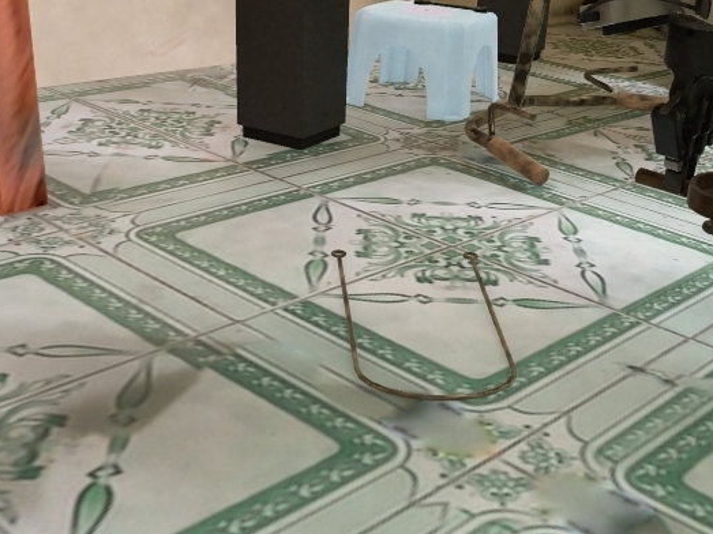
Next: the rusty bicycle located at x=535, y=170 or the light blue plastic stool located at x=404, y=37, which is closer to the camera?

The rusty bicycle.

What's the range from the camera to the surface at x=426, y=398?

81 centimetres.

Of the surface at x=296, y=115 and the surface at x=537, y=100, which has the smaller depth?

The surface at x=296, y=115.

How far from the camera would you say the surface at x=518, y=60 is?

153 centimetres.

